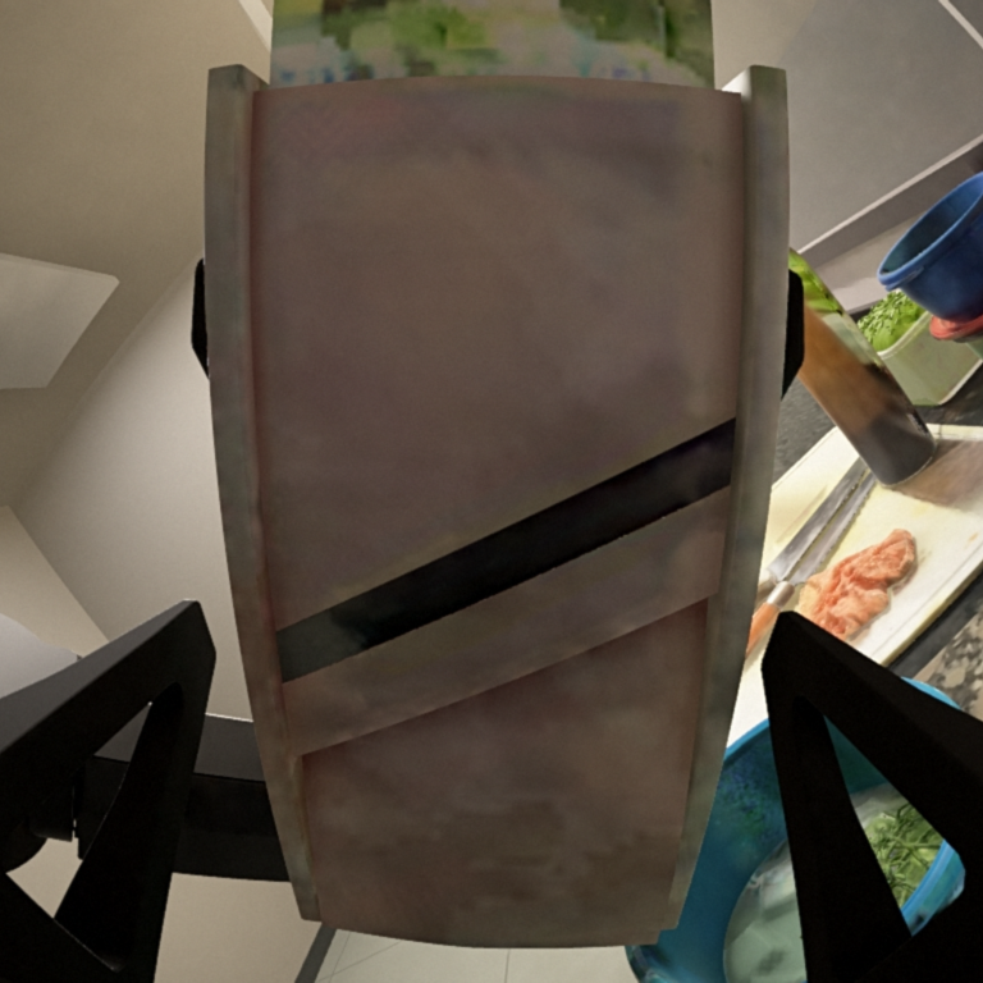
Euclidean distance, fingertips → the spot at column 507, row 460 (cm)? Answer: 3.1 centimetres
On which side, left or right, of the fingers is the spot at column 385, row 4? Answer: left
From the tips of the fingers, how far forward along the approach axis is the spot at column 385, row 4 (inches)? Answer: 1.1 inches
